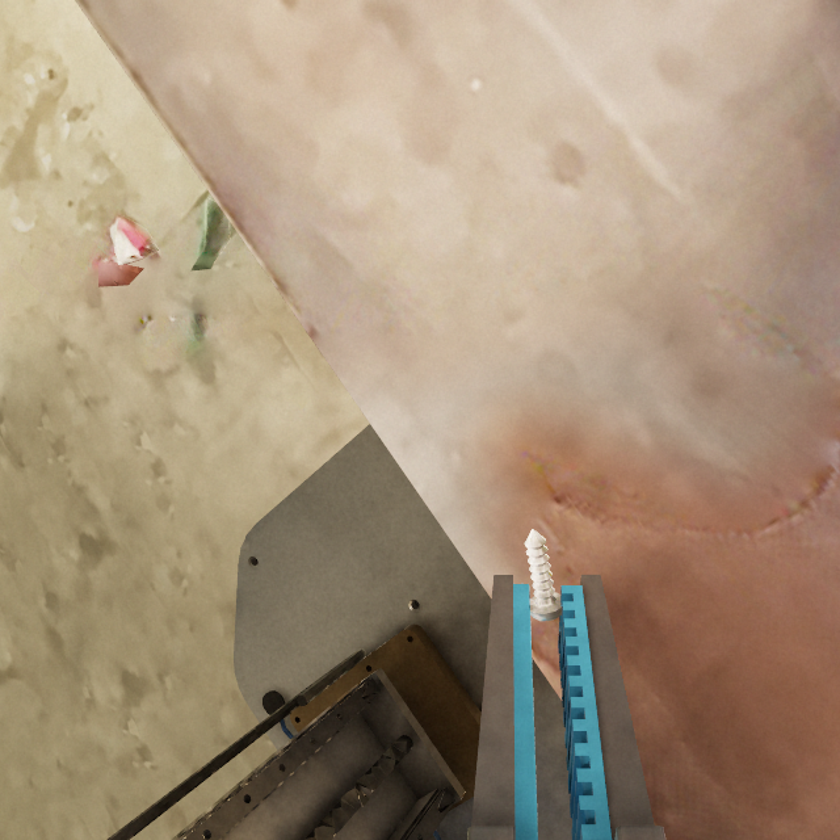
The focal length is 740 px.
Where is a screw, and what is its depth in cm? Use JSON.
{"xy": [547, 604], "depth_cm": 13.6}
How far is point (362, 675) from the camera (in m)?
0.753
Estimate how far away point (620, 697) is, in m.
0.115
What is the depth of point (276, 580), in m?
0.795
